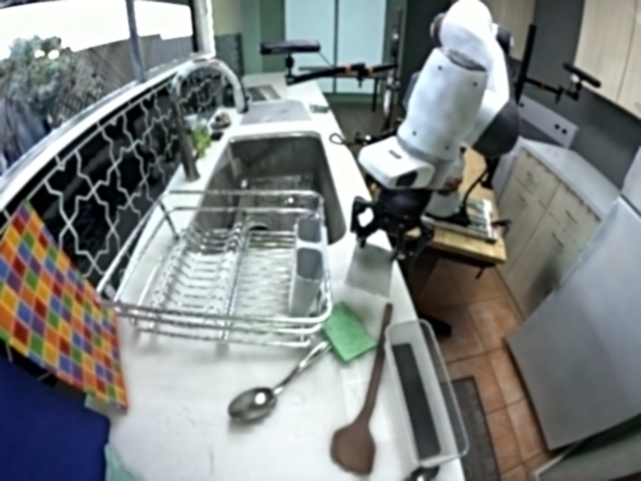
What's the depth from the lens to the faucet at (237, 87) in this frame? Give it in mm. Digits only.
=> 678
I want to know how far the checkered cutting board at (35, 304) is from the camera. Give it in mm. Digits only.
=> 219
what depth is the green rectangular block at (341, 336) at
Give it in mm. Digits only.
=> 451
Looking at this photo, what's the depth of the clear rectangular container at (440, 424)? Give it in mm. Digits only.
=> 339
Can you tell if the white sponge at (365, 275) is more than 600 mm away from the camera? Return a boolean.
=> false
